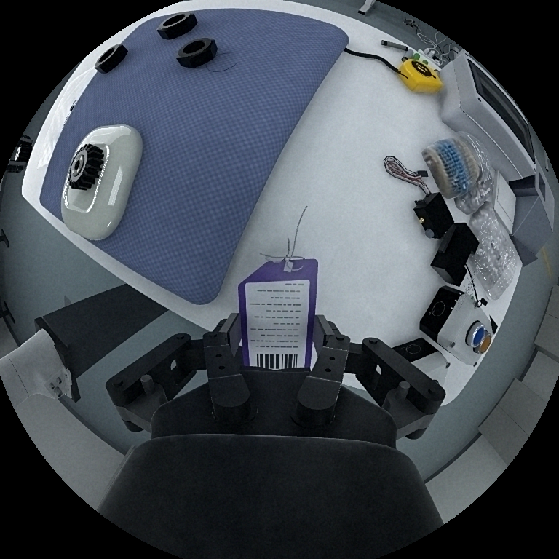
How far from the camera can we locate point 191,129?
154 mm

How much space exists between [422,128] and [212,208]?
288mm

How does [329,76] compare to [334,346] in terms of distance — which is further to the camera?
[329,76]

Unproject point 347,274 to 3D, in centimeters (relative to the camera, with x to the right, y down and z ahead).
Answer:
(7.4, -0.5, 21.2)

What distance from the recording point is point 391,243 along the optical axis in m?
0.205

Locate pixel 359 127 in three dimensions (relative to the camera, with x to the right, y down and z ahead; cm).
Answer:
(9.4, -17.7, 17.7)

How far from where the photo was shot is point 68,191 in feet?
0.458

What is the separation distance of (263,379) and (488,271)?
1.117 ft

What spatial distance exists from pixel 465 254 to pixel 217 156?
11.72 inches

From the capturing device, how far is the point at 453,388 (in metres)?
0.254

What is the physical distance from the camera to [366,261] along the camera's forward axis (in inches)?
8.24

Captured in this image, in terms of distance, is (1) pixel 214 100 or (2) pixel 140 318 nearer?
(1) pixel 214 100

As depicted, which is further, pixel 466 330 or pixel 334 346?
pixel 466 330

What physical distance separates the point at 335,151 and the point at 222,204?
135 mm

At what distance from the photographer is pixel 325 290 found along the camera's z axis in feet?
0.709

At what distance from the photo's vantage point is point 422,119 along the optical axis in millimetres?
168

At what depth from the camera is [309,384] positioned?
59 millimetres
